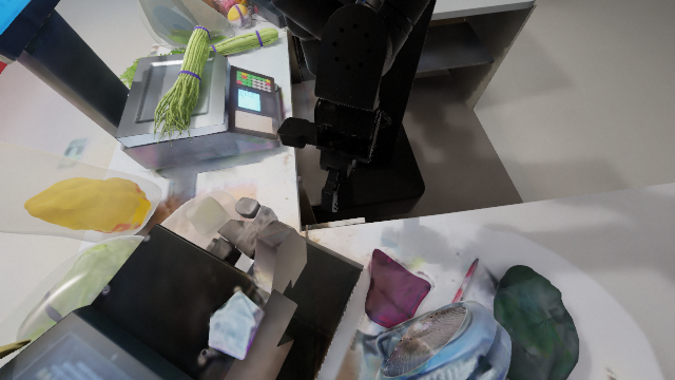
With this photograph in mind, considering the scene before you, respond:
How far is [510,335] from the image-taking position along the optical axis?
0.470m

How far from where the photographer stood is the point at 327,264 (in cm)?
58.2

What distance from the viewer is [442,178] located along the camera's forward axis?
157.7 cm

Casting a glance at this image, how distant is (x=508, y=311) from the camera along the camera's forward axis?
1.622 ft

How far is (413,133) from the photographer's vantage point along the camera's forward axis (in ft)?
5.769

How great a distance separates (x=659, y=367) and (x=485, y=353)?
1.729 ft

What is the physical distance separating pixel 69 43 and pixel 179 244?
0.757 m

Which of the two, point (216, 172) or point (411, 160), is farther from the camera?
point (411, 160)

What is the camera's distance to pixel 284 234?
9.02 inches

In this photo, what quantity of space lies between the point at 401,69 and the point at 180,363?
2.817 feet

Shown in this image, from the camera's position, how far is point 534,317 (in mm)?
467

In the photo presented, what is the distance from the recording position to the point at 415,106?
74.08 inches

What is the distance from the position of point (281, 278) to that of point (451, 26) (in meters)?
2.104

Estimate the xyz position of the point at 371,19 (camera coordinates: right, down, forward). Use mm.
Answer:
(35, -172, 241)

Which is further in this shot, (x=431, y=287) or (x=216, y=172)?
(x=216, y=172)

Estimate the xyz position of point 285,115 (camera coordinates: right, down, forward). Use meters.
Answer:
(-0.194, -0.276, 0.887)

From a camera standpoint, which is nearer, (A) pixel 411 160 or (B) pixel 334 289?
(B) pixel 334 289
